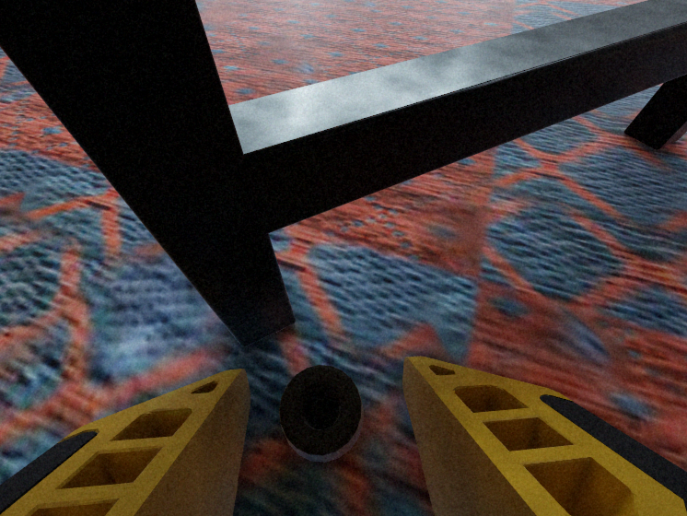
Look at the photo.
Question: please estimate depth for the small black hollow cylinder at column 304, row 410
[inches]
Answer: 3.5 inches

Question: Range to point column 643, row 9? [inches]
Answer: 3.9 inches

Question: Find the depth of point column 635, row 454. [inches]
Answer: 1.8 inches

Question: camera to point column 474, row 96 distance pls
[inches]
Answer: 2.8 inches

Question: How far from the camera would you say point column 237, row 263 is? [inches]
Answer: 2.9 inches

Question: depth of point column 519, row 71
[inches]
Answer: 2.9 inches

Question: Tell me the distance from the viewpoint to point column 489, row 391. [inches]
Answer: 2.7 inches

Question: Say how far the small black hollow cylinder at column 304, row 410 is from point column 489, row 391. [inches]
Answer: 2.0 inches

